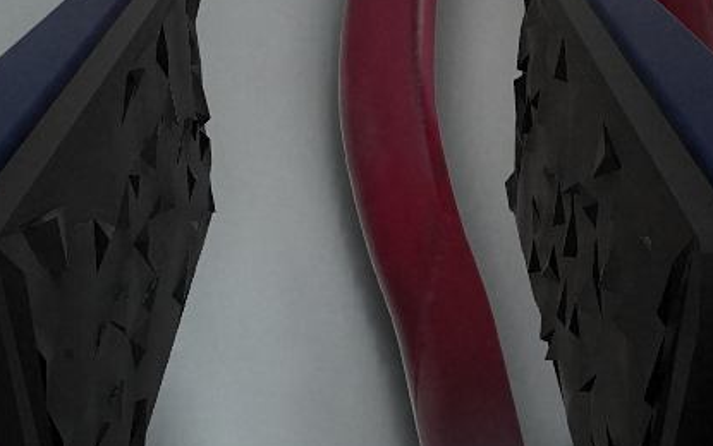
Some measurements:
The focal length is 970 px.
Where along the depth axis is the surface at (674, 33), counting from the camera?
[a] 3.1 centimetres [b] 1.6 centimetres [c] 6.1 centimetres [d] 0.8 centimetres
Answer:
[c]
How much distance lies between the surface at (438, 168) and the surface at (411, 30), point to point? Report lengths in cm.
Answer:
2.0 centimetres
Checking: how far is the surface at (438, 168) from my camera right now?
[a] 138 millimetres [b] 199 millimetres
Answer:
[a]
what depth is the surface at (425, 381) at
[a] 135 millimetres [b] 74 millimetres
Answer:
[a]
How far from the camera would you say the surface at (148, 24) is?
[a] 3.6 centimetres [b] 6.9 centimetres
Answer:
[b]
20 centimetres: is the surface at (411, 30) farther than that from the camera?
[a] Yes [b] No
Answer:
[b]
